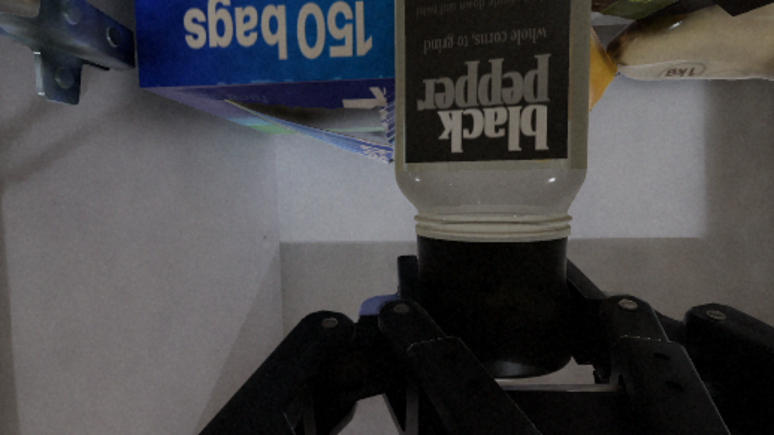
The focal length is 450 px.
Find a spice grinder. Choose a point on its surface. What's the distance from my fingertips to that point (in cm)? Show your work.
Where the fingertips would meet: pixel (478, 275), depth ≈ 16.6 cm
Spice grinder: pixel (472, 85), depth ≈ 11.8 cm
Forward = object depth − fingertip depth = 11.8 − 16.6 = -4.8 cm
Right of the fingertips ≈ -1.2 cm
Down from the fingertips ≈ -5.5 cm
Distance = √(forward² + right² + down²) = √((-4.8)² + (-1.2)² + (-5.5)²) = 7.4 cm
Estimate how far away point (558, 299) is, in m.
0.128
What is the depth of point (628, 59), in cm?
31.5
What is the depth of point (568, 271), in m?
0.143
